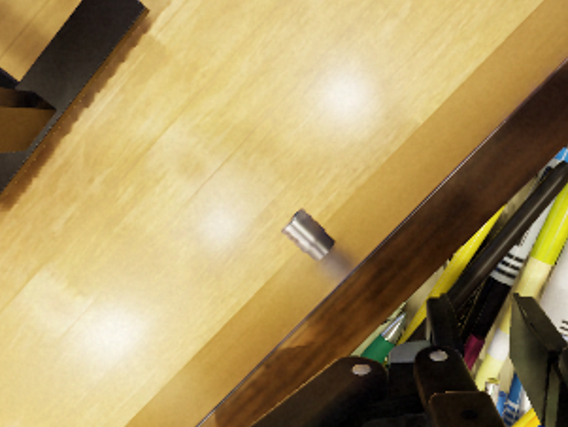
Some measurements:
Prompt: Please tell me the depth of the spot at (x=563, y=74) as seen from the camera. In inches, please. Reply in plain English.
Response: In camera coordinates, the spot at (x=563, y=74) has a depth of 4.8 inches.

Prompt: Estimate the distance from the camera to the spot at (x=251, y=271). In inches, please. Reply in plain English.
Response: Relative to the camera, the spot at (x=251, y=271) sits at a depth of 50.1 inches.

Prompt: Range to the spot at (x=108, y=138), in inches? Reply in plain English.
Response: In this image, the depth of the spot at (x=108, y=138) is roughly 49.2 inches.

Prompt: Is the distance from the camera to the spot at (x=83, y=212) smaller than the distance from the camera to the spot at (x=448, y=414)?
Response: nope

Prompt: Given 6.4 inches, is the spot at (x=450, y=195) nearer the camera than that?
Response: yep

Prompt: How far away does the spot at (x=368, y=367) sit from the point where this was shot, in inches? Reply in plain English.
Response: Measured from the camera, the spot at (x=368, y=367) is 4.4 inches away.

